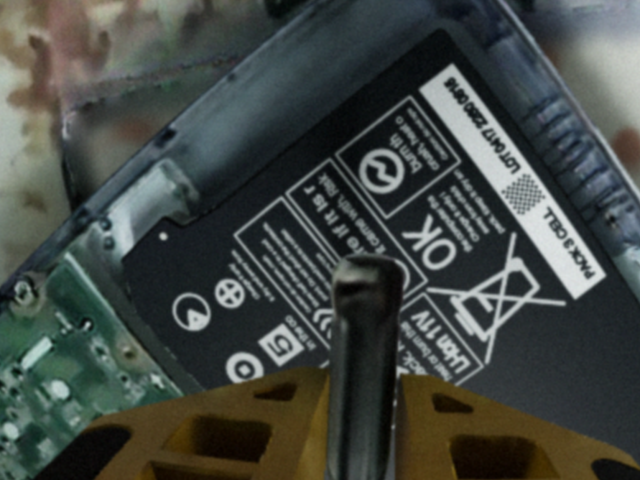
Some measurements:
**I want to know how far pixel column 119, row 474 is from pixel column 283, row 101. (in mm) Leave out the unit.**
88

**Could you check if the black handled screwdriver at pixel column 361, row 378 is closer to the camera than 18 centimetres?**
yes

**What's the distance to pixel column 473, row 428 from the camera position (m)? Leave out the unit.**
0.072

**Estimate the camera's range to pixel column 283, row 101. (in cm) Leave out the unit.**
12.9

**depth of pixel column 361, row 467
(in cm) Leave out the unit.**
9.0

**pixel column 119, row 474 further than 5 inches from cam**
no

